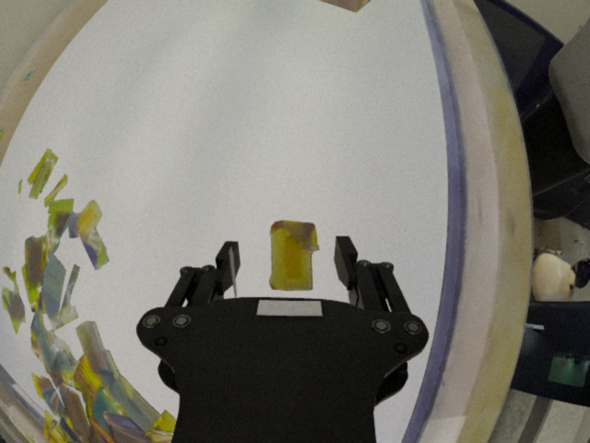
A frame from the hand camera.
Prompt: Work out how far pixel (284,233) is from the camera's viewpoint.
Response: 6 inches or so.

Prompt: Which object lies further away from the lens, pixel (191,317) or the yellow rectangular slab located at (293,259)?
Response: The yellow rectangular slab located at (293,259) is the more distant one.

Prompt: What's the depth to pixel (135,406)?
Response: Looks like 5 inches.

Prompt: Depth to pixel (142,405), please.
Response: It's roughly 5 inches from the lens.

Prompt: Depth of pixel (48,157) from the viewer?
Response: Looks like 7 inches.

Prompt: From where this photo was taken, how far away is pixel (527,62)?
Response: Maybe 22 inches.

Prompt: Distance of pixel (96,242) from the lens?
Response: Roughly 6 inches.

